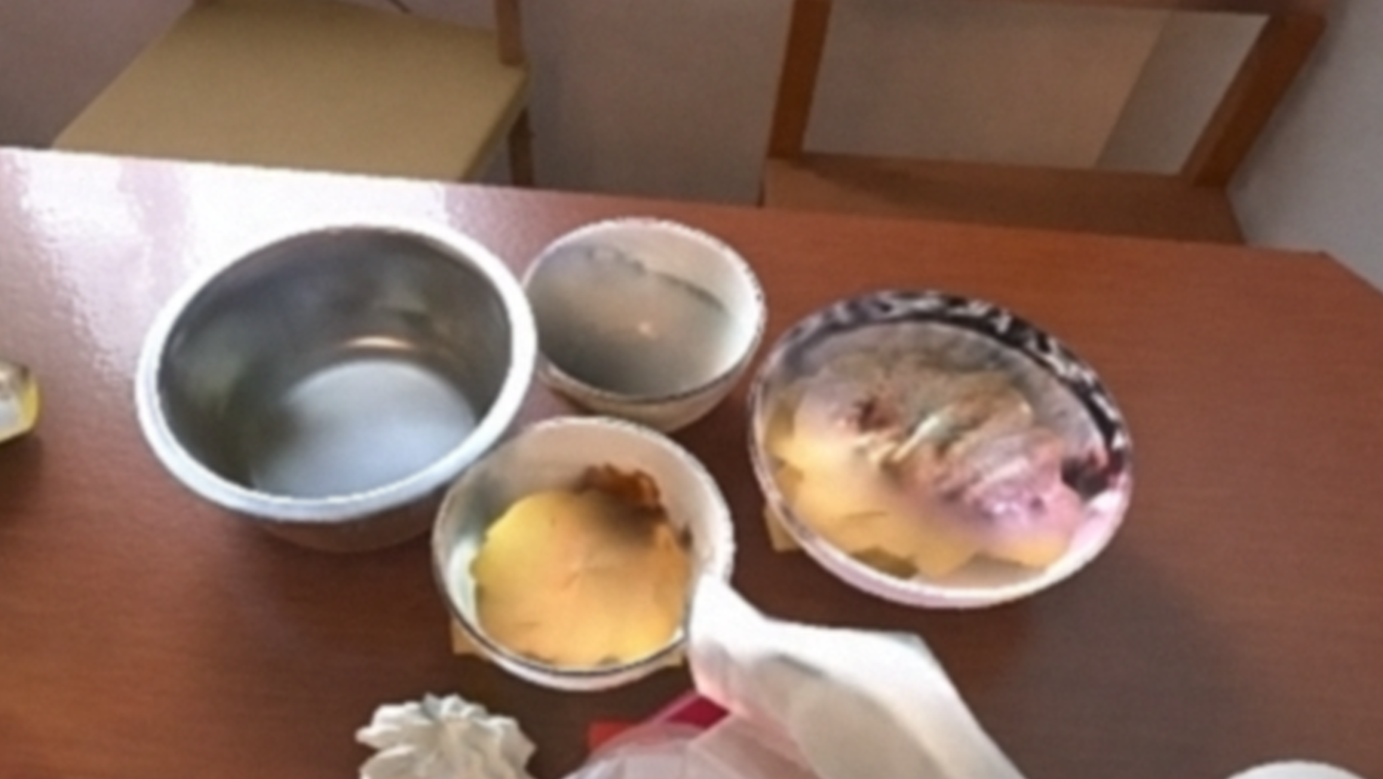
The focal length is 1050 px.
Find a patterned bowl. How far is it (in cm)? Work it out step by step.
Pixel: (1010, 486)
Opposite edges: (752, 449), (1131, 449)
Size in the image = 1131 − 752 = 379 px
Physical size ≈ 15.0 cm
Distance = focal length × physical size / size in the image = 1050 × 15.0 / 379 = 41.6 cm
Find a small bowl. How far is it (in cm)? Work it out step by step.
Pixel: (522, 553)
Opposite edges: (433, 553), (732, 553)
Size in the image = 732 − 433 = 299 px
Physical size ≈ 11.3 cm
Distance = focal length × physical size / size in the image = 1050 × 11.3 / 299 = 39.7 cm
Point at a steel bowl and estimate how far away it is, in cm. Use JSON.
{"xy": [341, 409], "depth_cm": 51.2}
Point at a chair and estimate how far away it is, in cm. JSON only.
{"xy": [375, 84], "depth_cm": 117.2}
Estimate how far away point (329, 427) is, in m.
0.506
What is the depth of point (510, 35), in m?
1.158
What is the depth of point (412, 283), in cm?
50.7
